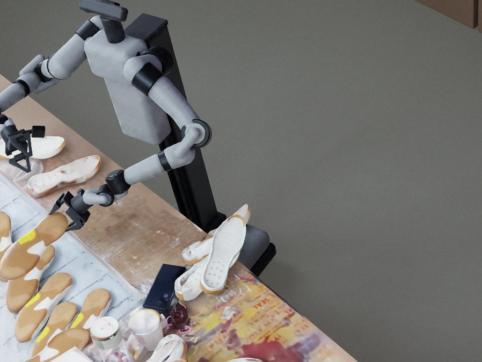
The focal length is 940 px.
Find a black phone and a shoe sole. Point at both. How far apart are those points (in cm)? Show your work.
Black phone: pixel (164, 297), depth ~ 284.9 cm
Shoe sole: pixel (21, 256), depth ~ 285.7 cm
Gap in the image plane ~ 45.4 cm
Depth gap = 285.7 - 284.9 = 0.8 cm
Total distance = sqrt(gap in the image plane**2 + depth gap**2) = sqrt(45.4**2 + 0.8**2) = 45.4 cm
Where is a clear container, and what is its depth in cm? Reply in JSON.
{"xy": [119, 353], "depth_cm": 262.6}
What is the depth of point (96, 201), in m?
2.86
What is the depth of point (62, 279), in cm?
301.3
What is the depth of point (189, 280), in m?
2.86
